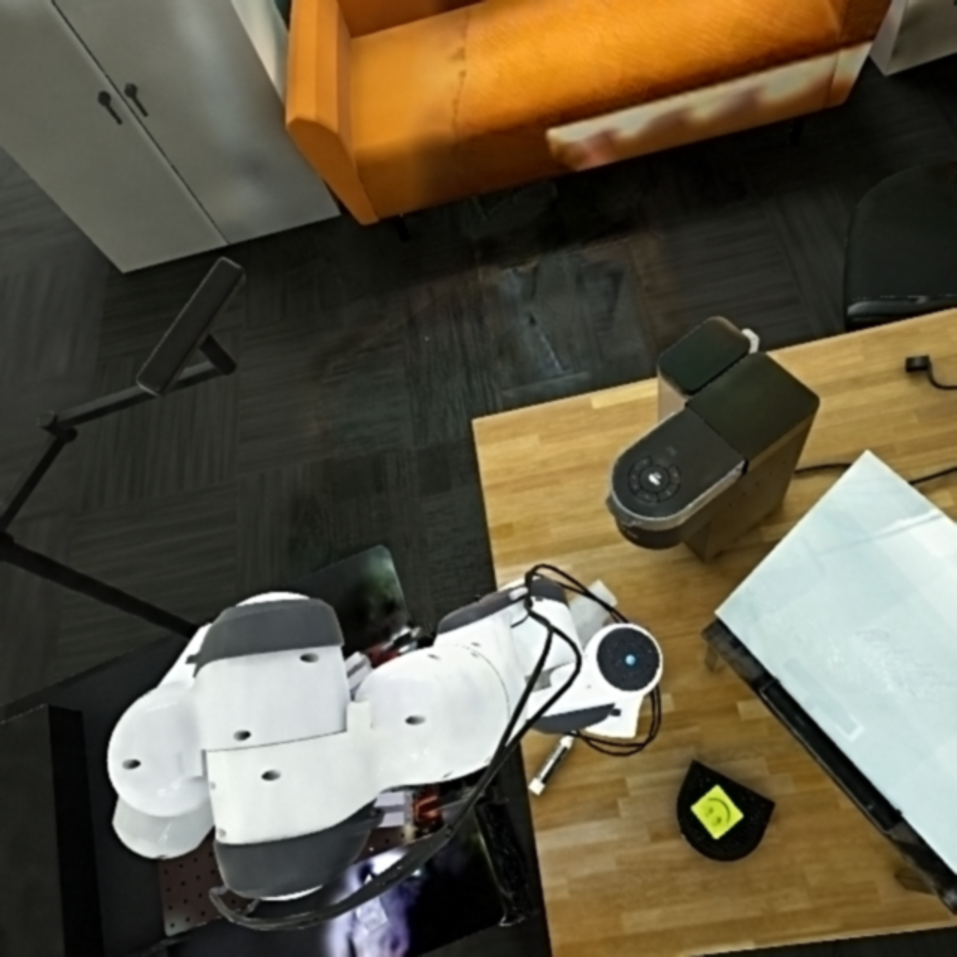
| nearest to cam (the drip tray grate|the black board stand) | black board stand |
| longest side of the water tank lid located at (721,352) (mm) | 123 |
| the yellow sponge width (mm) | 51 |
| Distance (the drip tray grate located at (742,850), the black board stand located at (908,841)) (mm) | 235 |
